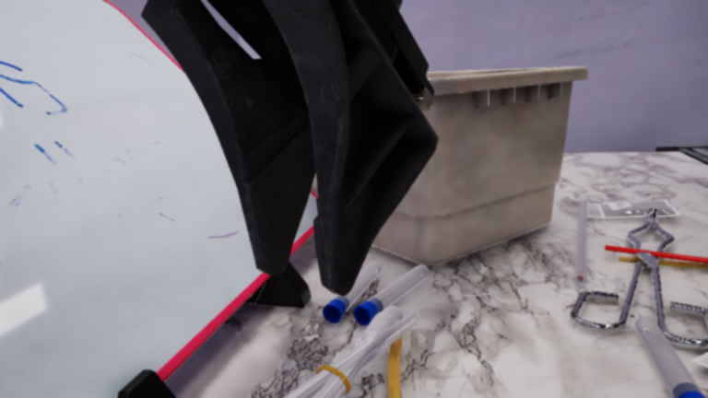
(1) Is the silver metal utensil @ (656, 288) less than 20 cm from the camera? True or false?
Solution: False.
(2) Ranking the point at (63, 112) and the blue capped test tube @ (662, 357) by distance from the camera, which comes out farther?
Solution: The point at (63, 112).
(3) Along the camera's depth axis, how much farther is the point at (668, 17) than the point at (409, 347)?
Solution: 52.0 cm.
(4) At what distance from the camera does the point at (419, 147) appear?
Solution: 22.4 cm.
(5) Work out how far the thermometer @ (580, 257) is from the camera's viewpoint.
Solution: 38.8 cm.
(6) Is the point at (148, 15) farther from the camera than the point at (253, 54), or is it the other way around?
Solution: The point at (253, 54).
